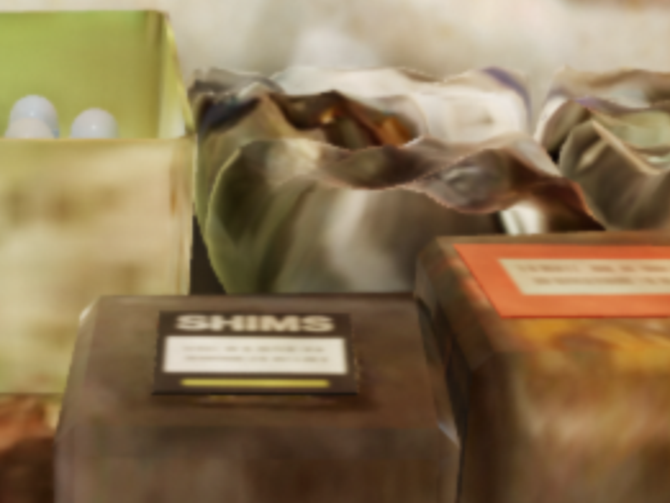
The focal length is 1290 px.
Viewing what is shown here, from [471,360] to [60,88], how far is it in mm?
246

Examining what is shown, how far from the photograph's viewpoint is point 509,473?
0.810ft

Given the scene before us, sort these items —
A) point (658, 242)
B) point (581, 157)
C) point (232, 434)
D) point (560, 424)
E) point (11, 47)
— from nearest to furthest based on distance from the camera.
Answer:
point (232, 434) → point (560, 424) → point (658, 242) → point (581, 157) → point (11, 47)

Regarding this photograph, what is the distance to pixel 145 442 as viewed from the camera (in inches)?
8.51

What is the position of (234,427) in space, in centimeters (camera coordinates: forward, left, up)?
(21.9, 1.7, -3.0)

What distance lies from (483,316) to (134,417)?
0.076 metres

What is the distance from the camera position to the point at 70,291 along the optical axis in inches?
11.56

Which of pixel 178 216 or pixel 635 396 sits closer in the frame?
pixel 635 396

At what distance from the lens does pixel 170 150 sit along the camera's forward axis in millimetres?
284

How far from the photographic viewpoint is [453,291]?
0.274 metres

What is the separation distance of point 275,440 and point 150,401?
2.4cm

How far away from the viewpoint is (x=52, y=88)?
44.4cm

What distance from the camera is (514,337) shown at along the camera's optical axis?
0.818ft

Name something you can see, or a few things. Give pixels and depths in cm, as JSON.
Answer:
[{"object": "brown box", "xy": [625, 409], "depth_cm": 24.6}, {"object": "small dark box", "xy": [281, 411], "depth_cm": 22.5}]

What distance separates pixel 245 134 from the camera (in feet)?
1.259

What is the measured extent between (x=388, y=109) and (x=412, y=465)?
0.200 meters

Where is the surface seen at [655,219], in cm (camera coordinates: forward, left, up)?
(33.1, -8.0, 0.8)

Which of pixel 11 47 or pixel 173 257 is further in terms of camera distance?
pixel 11 47
